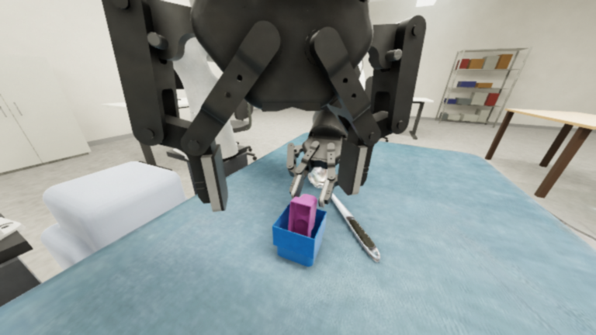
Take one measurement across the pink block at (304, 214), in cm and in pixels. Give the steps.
True size ~ 3.8 cm
Endpoints: (289, 213), (314, 216)
Size in the image = sqrt((314 - 289)**2 + (216 - 213)**2) = 25 px
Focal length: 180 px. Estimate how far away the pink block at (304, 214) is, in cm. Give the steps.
Distance = focal length * true size / size in the image = 180 * 3.8 / 25 = 27.4 cm
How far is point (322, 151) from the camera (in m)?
0.32
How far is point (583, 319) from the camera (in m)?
0.21
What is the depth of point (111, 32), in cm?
6.8
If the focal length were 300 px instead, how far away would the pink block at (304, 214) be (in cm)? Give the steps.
Distance = focal length * true size / size in the image = 300 * 3.8 / 25 = 45.6 cm
